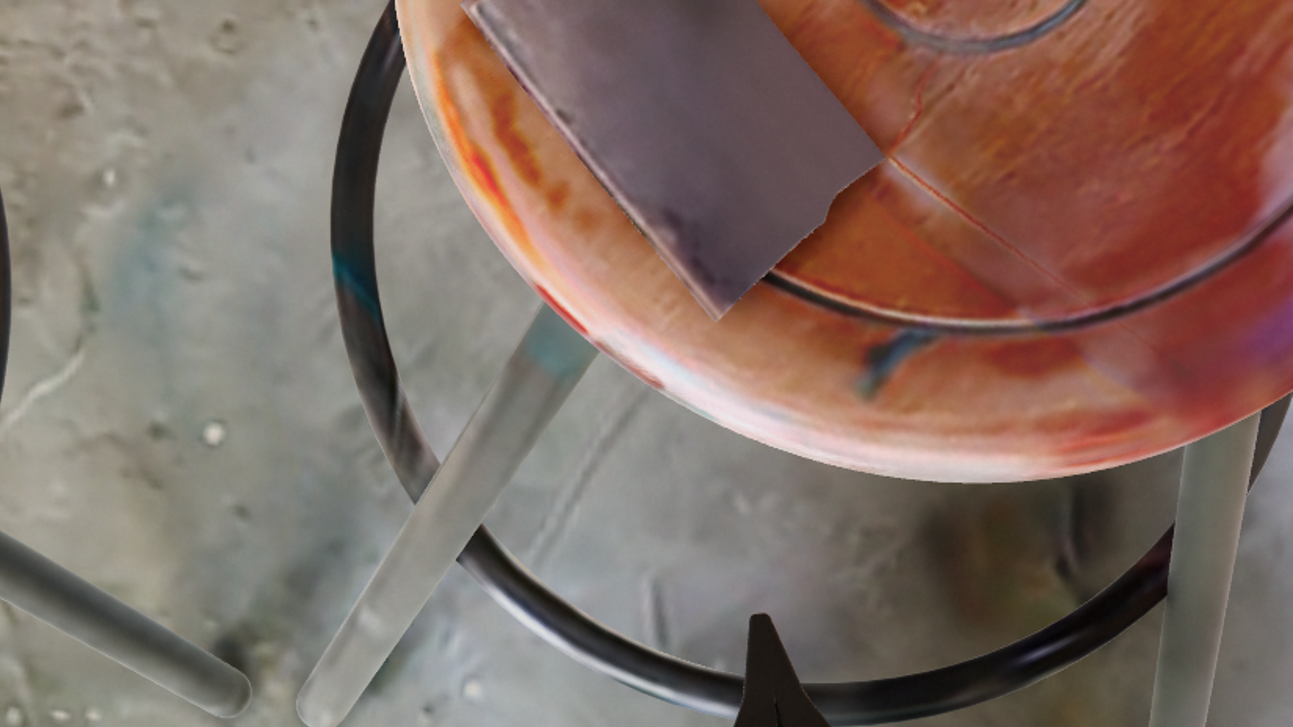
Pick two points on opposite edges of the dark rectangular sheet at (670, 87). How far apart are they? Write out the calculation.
Actual span: about 6.8 cm
Endpoints: (581, 159), (765, 12)
Apparent span = sqrt((765 - 581)^2 + (159 - 12)^2) = 236 px
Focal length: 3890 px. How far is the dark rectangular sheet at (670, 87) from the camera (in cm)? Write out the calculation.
Depth = focal length * actual span / apparent span = 3890 * 6.8 / 236 = 112.1 cm
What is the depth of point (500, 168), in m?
1.11
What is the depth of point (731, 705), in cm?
156.1
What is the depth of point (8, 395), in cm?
187.4
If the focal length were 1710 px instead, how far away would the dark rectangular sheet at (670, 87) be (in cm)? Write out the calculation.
Depth = focal length * actual span / apparent span = 1710 * 6.8 / 236 = 49.3 cm
